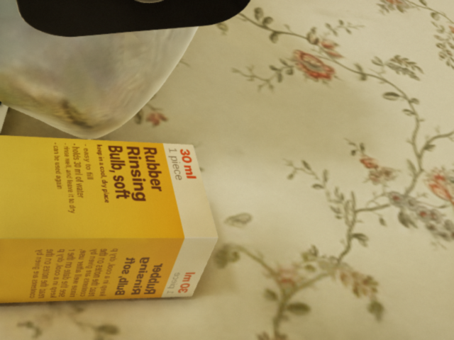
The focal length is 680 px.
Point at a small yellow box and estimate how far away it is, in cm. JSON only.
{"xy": [58, 218], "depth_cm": 23.0}
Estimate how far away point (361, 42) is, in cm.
43.6
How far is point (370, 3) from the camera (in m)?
0.471
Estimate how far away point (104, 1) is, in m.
0.064
